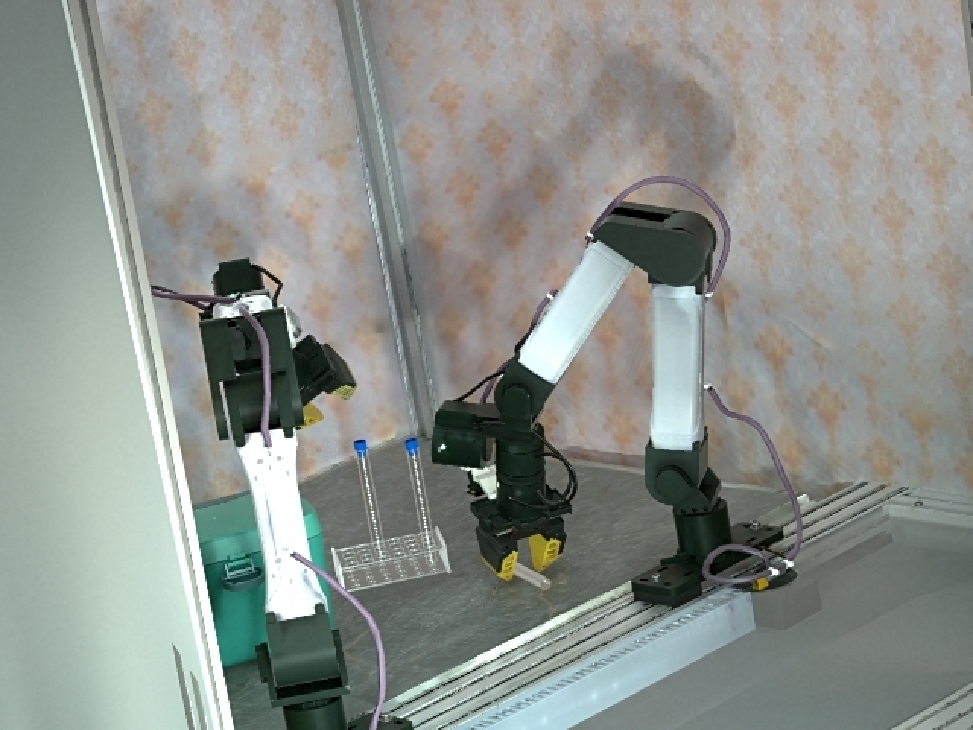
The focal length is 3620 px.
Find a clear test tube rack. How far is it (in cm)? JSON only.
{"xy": [441, 563], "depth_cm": 430.8}
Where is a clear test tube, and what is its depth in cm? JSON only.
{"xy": [364, 475], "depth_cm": 429.6}
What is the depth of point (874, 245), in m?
4.246
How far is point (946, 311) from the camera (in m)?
4.200
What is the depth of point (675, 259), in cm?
398.5
